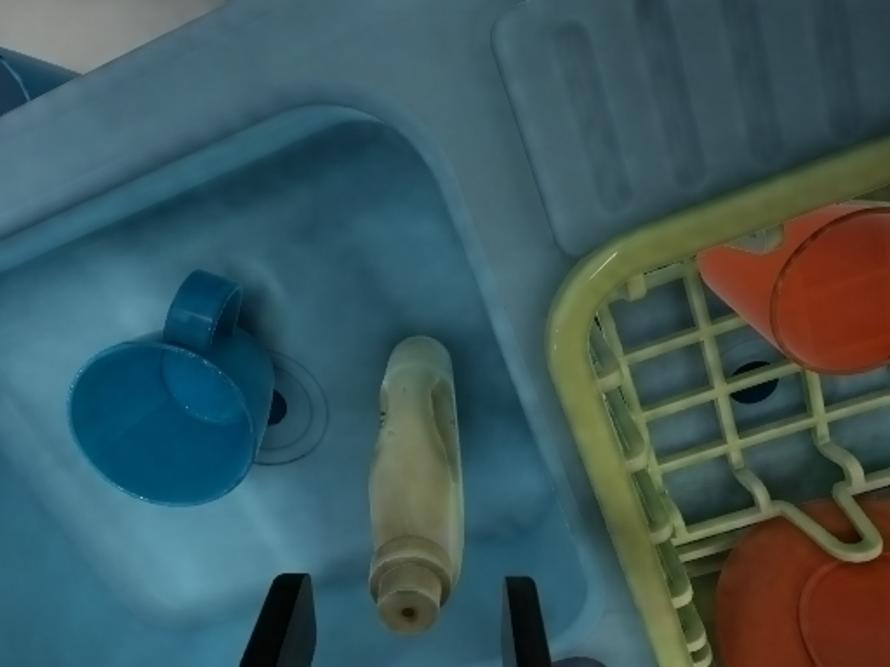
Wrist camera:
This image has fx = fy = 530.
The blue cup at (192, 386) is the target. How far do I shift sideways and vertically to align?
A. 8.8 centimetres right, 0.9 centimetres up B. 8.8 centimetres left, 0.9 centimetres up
B.
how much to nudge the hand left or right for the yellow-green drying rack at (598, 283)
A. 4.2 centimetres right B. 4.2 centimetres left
A.
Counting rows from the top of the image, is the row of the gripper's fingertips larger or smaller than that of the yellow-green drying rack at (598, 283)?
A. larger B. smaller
A.
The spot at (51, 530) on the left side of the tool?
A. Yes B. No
A.
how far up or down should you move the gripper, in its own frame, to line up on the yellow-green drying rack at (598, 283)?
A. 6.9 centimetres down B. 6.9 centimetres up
B.
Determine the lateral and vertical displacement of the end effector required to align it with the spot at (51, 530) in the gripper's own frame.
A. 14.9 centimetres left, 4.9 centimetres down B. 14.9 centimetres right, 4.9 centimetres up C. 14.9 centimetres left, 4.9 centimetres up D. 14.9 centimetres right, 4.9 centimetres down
A.
